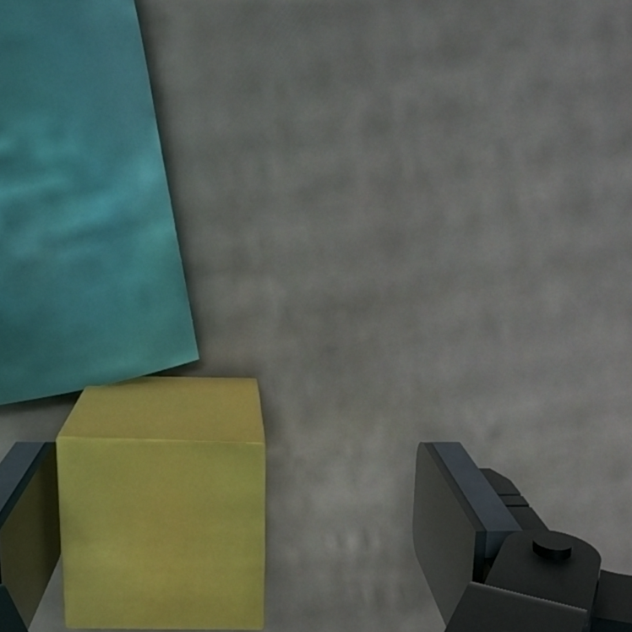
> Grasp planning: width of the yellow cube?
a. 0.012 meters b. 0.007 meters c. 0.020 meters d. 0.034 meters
d
